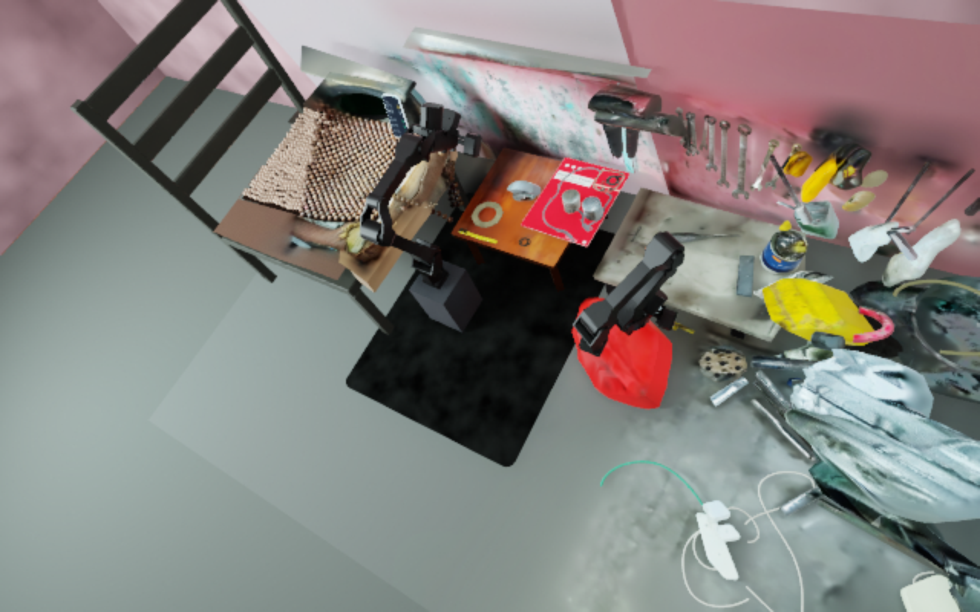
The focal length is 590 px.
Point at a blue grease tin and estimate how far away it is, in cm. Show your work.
Location: (774, 259)
Opposite edges: (772, 273), (795, 231)
Size in the image = √((795 − 772)² + (273 − 231)²) = 48 px
True size ≈ 13.1 cm
Depth = focal length × true size / size in the image = 590 × 13.1 / 48 = 161.0 cm
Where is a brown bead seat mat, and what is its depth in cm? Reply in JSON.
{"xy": [268, 172], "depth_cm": 207.1}
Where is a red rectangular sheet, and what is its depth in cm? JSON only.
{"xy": [550, 213], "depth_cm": 190.3}
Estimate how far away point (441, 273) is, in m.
1.866
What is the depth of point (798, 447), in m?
1.575
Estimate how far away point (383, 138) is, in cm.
199.5
